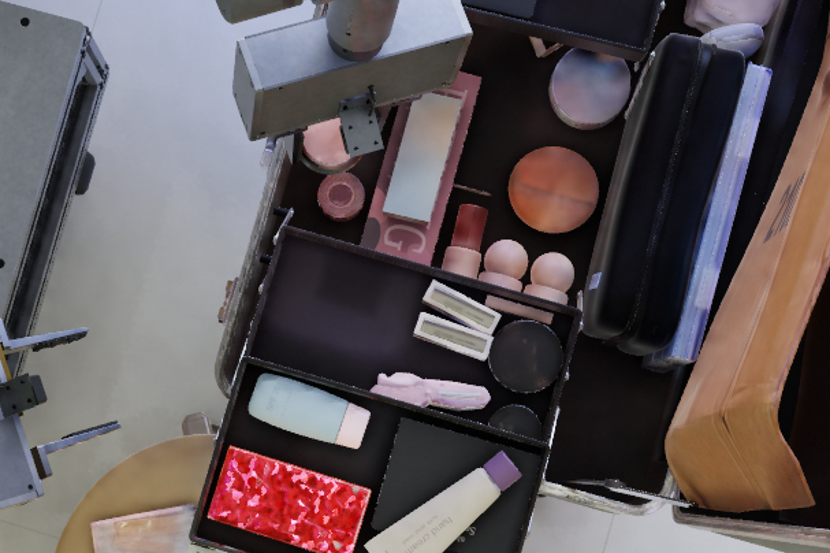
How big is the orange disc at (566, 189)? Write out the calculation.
True size ≈ 8.1 cm
Endpoints: (508, 189), (598, 189)
Size in the image = 598 - 508 = 90 px
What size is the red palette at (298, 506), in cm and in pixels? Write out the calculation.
True size ≈ 12.2 cm
Endpoints: (217, 481), (360, 526)
Size in the image = √((360 - 217)² + (526 - 481)²) = 150 px
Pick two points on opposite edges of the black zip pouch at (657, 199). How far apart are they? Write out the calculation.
True size ≈ 26.8 cm
Endpoints: (618, 348), (701, 38)
Size in the image = √((701 - 618)² + (348 - 38)²) = 321 px
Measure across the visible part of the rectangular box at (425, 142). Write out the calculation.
True size ≈ 11.7 cm
Endpoints: (404, 220), (439, 94)
Size in the image = √((439 - 404)² + (220 - 94)²) = 131 px
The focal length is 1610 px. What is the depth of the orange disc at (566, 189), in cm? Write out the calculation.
Distance from the camera = focal length · true size / size in the image = 1610 · 8.1 / 90 = 144.9 cm
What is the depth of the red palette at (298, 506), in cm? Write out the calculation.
Distance from the camera = focal length · true size / size in the image = 1610 · 12.2 / 150 = 130.9 cm
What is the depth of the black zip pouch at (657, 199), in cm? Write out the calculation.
Distance from the camera = focal length · true size / size in the image = 1610 · 26.8 / 321 = 134.4 cm
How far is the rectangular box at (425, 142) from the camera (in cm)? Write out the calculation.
Distance from the camera = focal length · true size / size in the image = 1610 · 11.7 / 131 = 143.8 cm
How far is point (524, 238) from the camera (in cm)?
146.7
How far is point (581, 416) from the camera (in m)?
1.452
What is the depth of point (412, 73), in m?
1.181
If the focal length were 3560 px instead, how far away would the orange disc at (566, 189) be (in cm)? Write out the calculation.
Distance from the camera = focal length · true size / size in the image = 3560 · 8.1 / 90 = 320.4 cm
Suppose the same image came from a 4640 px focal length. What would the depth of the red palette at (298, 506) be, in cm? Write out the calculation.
Distance from the camera = focal length · true size / size in the image = 4640 · 12.2 / 150 = 377.4 cm
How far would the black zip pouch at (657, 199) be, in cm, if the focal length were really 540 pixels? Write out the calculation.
Distance from the camera = focal length · true size / size in the image = 540 · 26.8 / 321 = 45.1 cm
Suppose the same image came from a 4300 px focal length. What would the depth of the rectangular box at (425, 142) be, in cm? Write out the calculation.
Distance from the camera = focal length · true size / size in the image = 4300 · 11.7 / 131 = 384.0 cm
